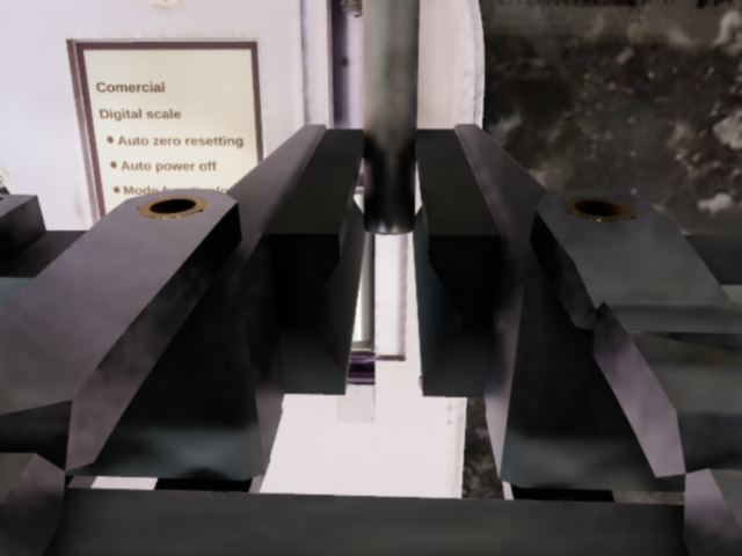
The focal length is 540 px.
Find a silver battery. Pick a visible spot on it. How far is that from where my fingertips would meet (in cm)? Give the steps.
Where the fingertips would meet: pixel (389, 186), depth ≈ 10.8 cm
Silver battery: pixel (395, 75), depth ≈ 9.7 cm
Ahead = object depth - fingertip depth = 9.7 - 10.8 = -1.1 cm
Right of the fingertips ≈ 0.1 cm
Down from the fingertips ≈ -1.8 cm
Total distance = sqrt(ahead^2 + right^2 + down^2) = sqrt((-1.1)^2 + 0.1^2 + (-1.8)^2) = 2.1 cm
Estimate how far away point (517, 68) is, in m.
0.164
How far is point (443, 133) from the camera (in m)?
0.101
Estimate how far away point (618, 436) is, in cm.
5.2
